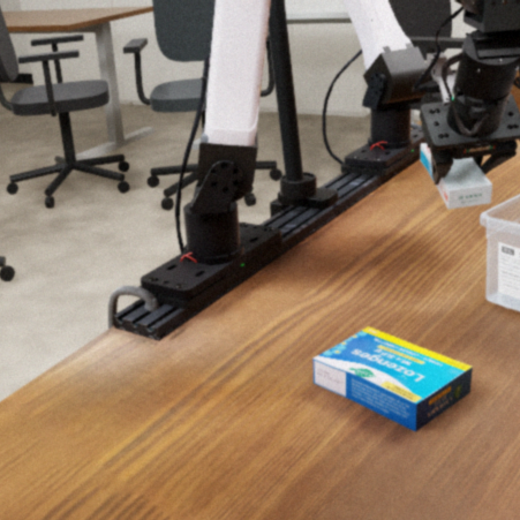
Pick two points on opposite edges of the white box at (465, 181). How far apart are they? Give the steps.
Real span: about 6.0 cm
Endpoints: (436, 186), (487, 179)
Span in pixels = sqrt((487 - 436)^2 + (186 - 179)^2) = 51 px
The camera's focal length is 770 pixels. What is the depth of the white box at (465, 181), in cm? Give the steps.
Distance = focal length * real span / span in pixels = 770 * 6.0 / 51 = 90.6 cm
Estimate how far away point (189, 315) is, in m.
0.84
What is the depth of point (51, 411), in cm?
70.5
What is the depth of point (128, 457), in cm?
63.1
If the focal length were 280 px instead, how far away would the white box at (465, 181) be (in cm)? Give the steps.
Distance = focal length * real span / span in pixels = 280 * 6.0 / 51 = 32.9 cm
